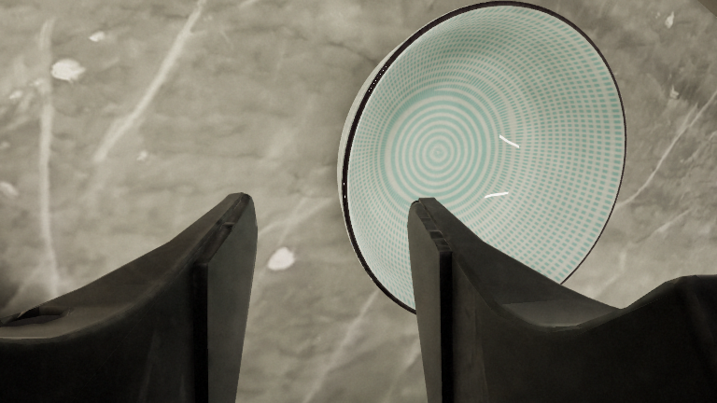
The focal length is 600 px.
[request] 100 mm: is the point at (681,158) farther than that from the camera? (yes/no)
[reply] Yes
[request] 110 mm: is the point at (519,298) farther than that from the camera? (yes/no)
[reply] No
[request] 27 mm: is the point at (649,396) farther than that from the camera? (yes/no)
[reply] Yes
